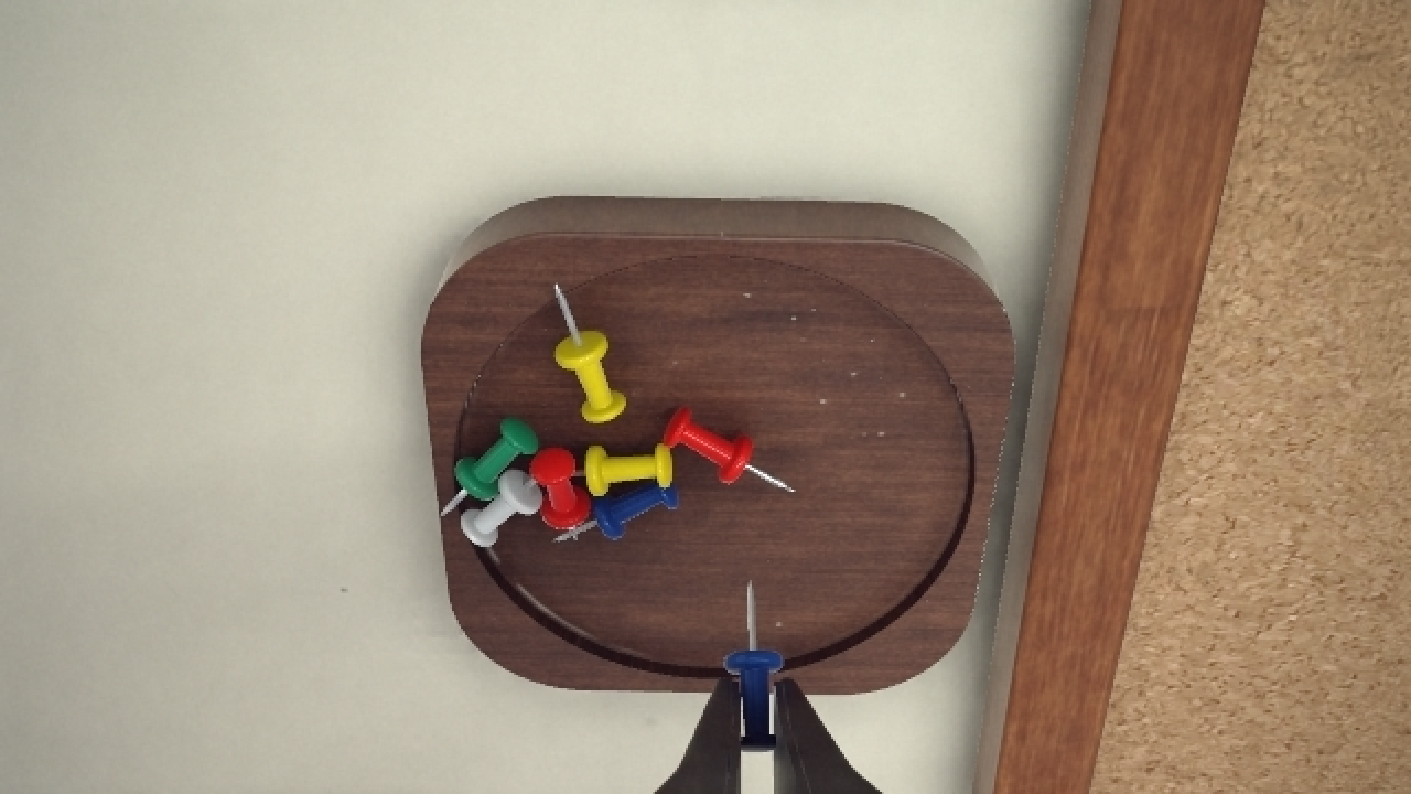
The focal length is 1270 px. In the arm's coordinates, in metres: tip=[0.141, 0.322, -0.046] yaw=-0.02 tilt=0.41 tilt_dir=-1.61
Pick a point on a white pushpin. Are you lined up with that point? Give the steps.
White pushpin: pixel (479, 521)
Going straight down, the gripper lands at: (752, 524)
Offset right in the picture ≈ -0.044 m
Offset up in the picture ≈ 0.003 m
Picture right, in the arm's axes = (cos(yaw), sin(yaw)) = (cos(-0.02), sin(-0.02)) = (1.000, -0.020)
Picture up, in the arm's axes = (-sin(yaw), cos(yaw)) = (0.020, 1.000)
Move = offset right * picture right + offset up * picture up = -0.044 * (1.000, -0.020) + 0.003 * (0.020, 1.000) = (-0.044, 0.004) m
New position = tip + move = (0.141, 0.322) + (-0.044, 0.004) = (0.097, 0.326) m
Length of the move = sqrt((-0.044)^2 + 0.004^2) = 0.044 m
Lined up (within 0.02 m)? 0.044 >= 0.02, so no
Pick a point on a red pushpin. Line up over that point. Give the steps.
Red pushpin: pixel (680, 428)
Going straight down, the gripper lands at: (752, 524)
Offset right in the picture ≈ -0.011 m
Offset up in the picture ≈ 0.023 m
Picture right, in the arm's axes = (cos(yaw), sin(yaw)) = (cos(-0.02), sin(-0.02)) = (1.000, -0.020)
Picture up, in the arm's axes = (-sin(yaw), cos(yaw)) = (0.020, 1.000)
Move = offset right * picture right + offset up * picture up = -0.011 * (1.000, -0.020) + 0.023 * (0.020, 1.000) = (-0.011, 0.023) m
New position = tip + move = (0.141, 0.322) + (-0.011, 0.023) = (0.130, 0.345) m
Length of the move = sqrt((-0.011)^2 + 0.023^2) = 0.025 m
Lined up before the move (within 0.02 m)? 0.025 >= 0.02, so no
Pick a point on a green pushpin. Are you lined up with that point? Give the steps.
Green pushpin: pixel (525, 442)
Going straight down, the gripper lands at: (752, 524)
Offset right in the picture ≈ -0.035 m
Offset up in the picture ≈ 0.019 m
Picture right, in the arm's axes = (cos(yaw), sin(yaw)) = (cos(-0.02), sin(-0.02)) = (1.000, -0.020)
Picture up, in the arm's axes = (-sin(yaw), cos(yaw)) = (0.020, 1.000)
Move = offset right * picture right + offset up * picture up = -0.035 * (1.000, -0.020) + 0.019 * (0.020, 1.000) = (-0.035, 0.020) m
New position = tip + move = (0.141, 0.322) + (-0.035, 0.020) = (0.106, 0.342) m
Length of the move = sqrt((-0.035)^2 + 0.020^2) = 0.040 m
Lined up (within 0.02 m)? 0.040 >= 0.02, so no
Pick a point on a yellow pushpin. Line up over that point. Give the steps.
Yellow pushpin: pixel (587, 358)
Going straight down, the gripper lands at: (752, 524)
Offset right in the picture ≈ -0.025 m
Offset up in the picture ≈ 0.036 m
Picture right, in the arm's axes = (cos(yaw), sin(yaw)) = (cos(-0.02), sin(-0.02)) = (1.000, -0.020)
Picture up, in the arm's axes = (-sin(yaw), cos(yaw)) = (0.020, 1.000)
Move = offset right * picture right + offset up * picture up = -0.025 * (1.000, -0.020) + 0.036 * (0.020, 1.000) = (-0.024, 0.036) m
New position = tip + move = (0.141, 0.322) + (-0.024, 0.036) = (0.117, 0.358) m
Length of the move = sqrt((-0.024)^2 + 0.036^2) = 0.043 m
Lined up before the move (within 0.02 m)? 0.043 >= 0.02, so no
